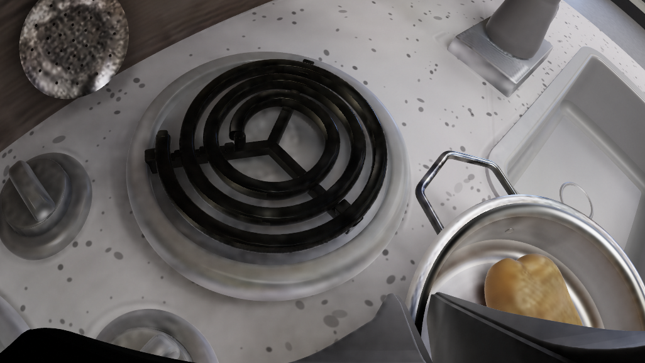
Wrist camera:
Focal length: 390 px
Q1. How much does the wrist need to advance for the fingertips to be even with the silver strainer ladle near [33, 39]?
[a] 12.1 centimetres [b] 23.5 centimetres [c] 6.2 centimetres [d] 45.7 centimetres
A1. c

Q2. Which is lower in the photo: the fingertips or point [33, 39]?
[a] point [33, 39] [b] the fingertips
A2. b

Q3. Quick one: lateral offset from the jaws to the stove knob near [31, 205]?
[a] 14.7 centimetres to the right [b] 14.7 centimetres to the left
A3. b

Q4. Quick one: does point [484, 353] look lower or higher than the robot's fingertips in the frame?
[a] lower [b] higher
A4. a

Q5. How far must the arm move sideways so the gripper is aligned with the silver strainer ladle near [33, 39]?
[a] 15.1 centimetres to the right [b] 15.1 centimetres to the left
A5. b

